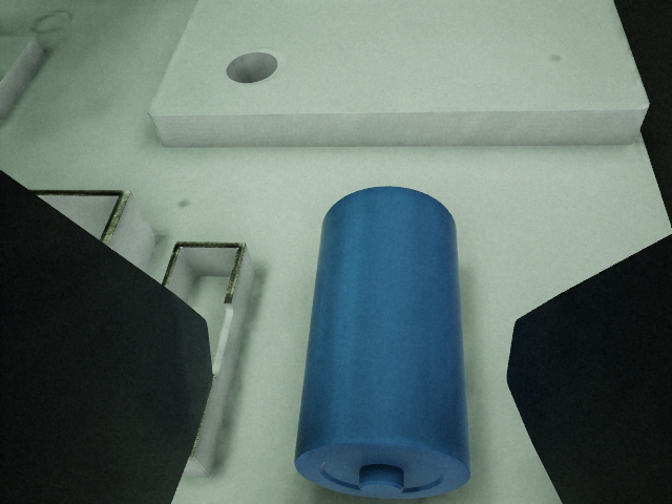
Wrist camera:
<question>will need to grip the large blue cylinder, how wide is it</question>
<answer>3.1 centimeters</answer>
<question>Longest side of the large blue cylinder — how long?</question>
<answer>6.3 centimeters</answer>
